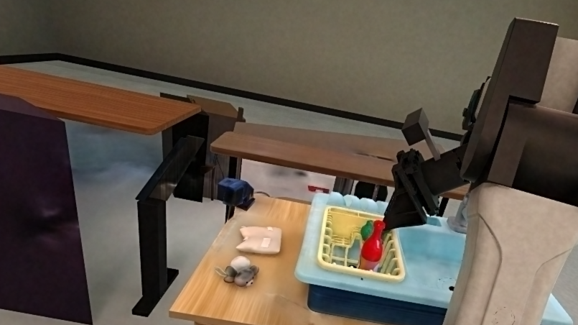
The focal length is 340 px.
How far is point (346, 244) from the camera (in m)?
0.607
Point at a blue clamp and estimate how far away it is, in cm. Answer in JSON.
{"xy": [231, 188], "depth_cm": 66.4}
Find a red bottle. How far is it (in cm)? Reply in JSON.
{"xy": [371, 260], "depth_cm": 50.7}
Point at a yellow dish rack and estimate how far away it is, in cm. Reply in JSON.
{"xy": [343, 218], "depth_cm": 61.9}
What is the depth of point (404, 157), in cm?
51.8
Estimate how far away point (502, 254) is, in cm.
21.2
